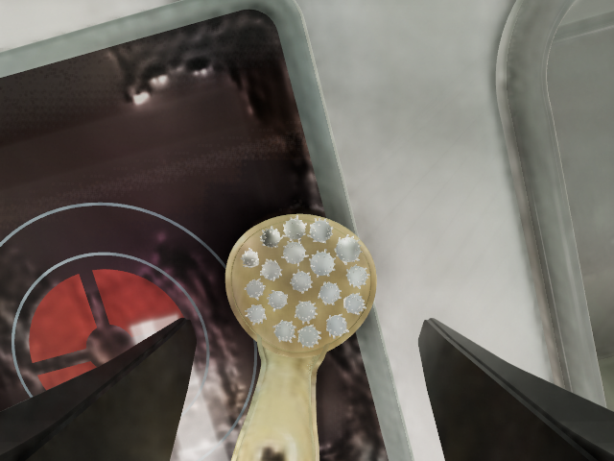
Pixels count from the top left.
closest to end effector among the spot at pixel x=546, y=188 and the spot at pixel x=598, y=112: The spot at pixel x=546, y=188
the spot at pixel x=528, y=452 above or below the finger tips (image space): Below
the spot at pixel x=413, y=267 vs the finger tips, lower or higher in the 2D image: Higher
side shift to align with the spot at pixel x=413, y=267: 3.3 cm right
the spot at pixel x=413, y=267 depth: 14.4 cm
